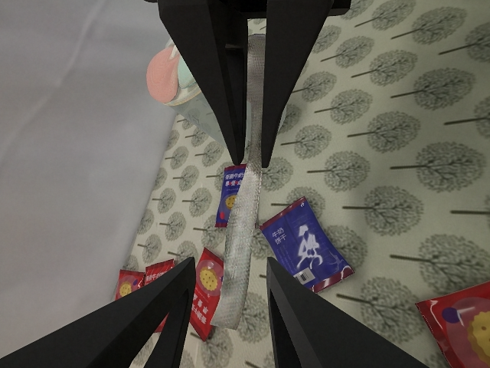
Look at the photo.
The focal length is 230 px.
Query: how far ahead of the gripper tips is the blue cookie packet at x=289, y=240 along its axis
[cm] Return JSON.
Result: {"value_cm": 12.9}
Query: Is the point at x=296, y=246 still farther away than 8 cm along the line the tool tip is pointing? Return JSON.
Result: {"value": true}
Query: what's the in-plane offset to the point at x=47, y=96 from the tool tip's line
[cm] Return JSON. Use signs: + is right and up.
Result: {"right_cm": -30.6, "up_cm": 8.8}
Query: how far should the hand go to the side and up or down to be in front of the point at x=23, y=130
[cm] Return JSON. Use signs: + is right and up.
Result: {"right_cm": -31.7, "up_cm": 4.1}
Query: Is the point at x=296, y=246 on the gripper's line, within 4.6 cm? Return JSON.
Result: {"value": false}
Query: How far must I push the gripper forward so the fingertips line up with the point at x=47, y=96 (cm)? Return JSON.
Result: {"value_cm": 29.5}
